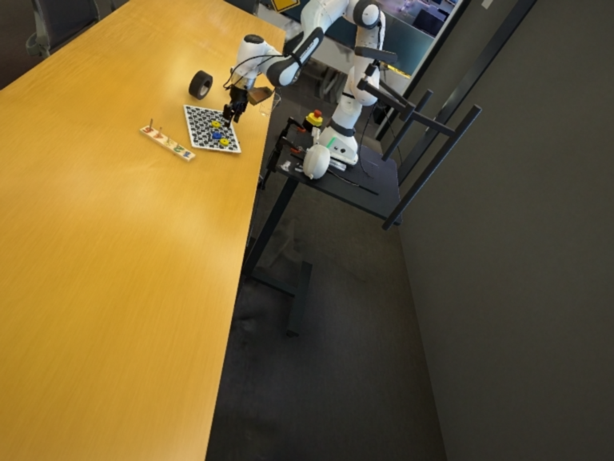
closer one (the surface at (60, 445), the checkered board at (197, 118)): surface at (60, 445)
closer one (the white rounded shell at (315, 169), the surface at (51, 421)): surface at (51, 421)
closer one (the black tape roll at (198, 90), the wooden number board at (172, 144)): wooden number board
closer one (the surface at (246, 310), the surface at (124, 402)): surface at (124, 402)
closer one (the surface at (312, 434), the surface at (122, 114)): surface at (122, 114)
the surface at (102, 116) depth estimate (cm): 155
